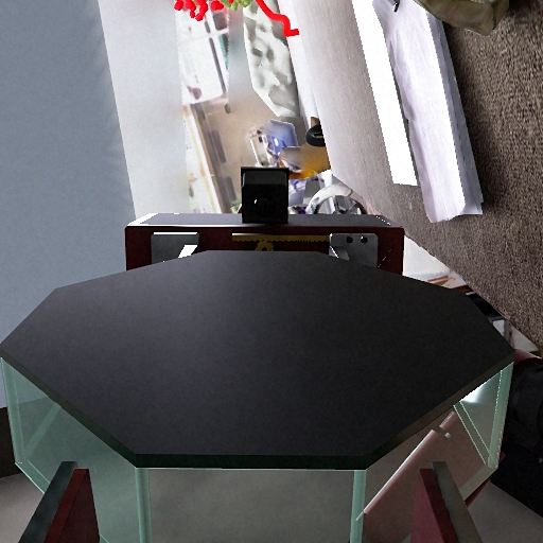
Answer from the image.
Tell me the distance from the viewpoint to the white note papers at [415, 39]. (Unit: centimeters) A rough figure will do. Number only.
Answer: 47
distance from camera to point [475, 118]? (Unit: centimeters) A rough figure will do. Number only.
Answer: 40
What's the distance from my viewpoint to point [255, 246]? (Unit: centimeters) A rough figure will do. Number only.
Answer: 34
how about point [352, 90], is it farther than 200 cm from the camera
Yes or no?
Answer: no
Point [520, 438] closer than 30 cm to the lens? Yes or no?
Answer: no
